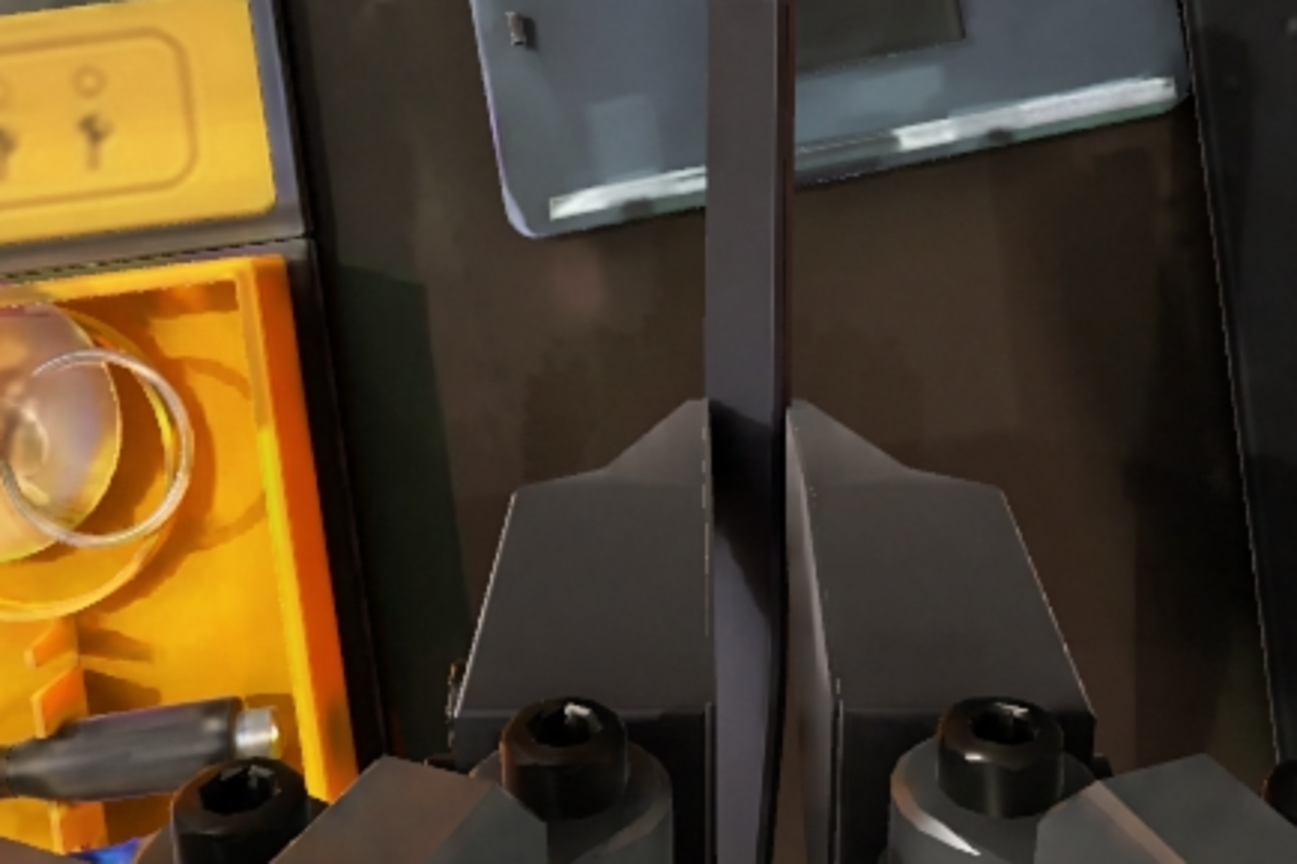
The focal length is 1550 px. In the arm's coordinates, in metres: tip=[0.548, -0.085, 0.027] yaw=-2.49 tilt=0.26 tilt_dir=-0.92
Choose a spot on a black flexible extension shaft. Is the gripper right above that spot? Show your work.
Black flexible extension shaft: pixel (70, 760)
Where the gripper would land: (734, 364)
Gap right in the picture ≈ -0.077 m
Gap up in the picture ≈ -0.045 m
Picture right, in the arm's axes = (cos(yaw), sin(yaw)) = (cos(-2.49), sin(-2.49)) = (-0.795, -0.606)
Picture up, in the arm's axes = (-sin(yaw), cos(yaw)) = (0.606, -0.795)
Move = gap right × picture right + gap up × picture up = -0.077 × (-0.795, -0.606) + (-0.045) × (0.606, -0.795) = (0.034, 0.082) m
Target = tip + move = (0.548, -0.085) + (0.034, 0.082) = (0.582, -0.003) m
Distance to move = √(0.034² + 0.082²) = 0.089 m
Lined up (within 0.02 m)? 0.089 ≥ 0.02, so no
